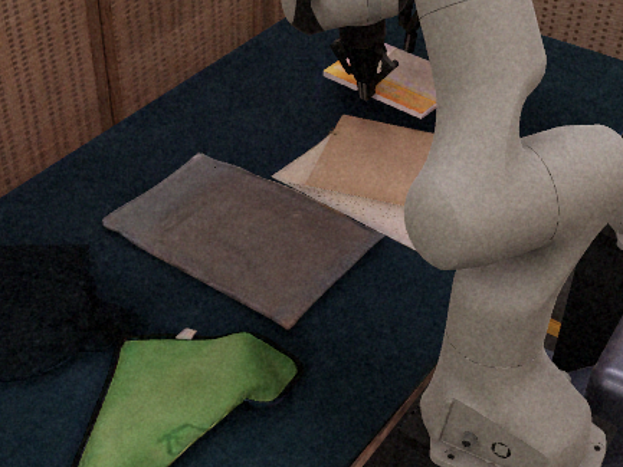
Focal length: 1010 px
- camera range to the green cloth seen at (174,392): 1.23 m.
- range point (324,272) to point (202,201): 0.23 m.
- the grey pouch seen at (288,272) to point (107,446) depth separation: 0.24 m.
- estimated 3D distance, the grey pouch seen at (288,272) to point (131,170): 0.36 m.
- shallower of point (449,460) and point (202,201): Point (449,460).
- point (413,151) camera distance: 1.65 m.
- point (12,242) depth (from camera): 1.46 m.
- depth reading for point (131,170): 1.60 m.
